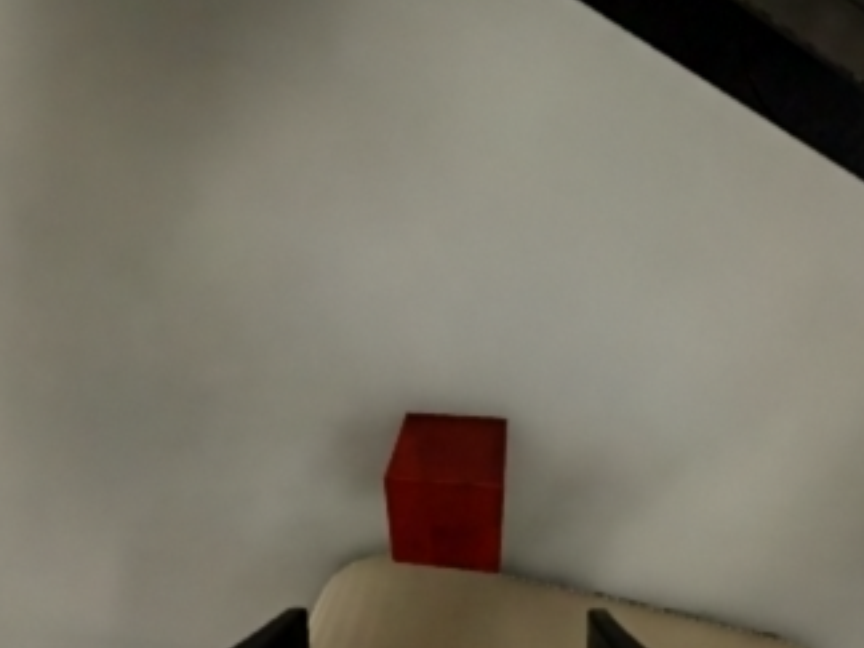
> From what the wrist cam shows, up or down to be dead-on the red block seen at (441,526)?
Pointing the TCP at the red block seen at (441,526) means moving it in the image up.
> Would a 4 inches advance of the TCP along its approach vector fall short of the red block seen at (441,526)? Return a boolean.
false
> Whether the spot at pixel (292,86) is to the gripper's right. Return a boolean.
false
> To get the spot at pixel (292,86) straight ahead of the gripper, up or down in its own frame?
For pointing at the spot at pixel (292,86), the required vertical shift in the tool frame is up.
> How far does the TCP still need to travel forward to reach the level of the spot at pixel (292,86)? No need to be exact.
To be level with the spot at pixel (292,86), the gripper must still advance 2 inches.
